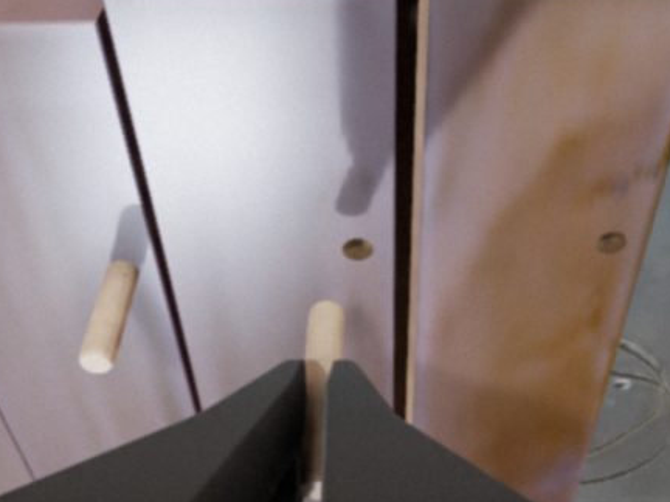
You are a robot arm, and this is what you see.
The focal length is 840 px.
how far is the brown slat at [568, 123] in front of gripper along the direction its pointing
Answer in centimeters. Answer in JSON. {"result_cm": 1.9}
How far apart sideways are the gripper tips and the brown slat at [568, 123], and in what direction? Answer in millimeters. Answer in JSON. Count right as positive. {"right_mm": 37}
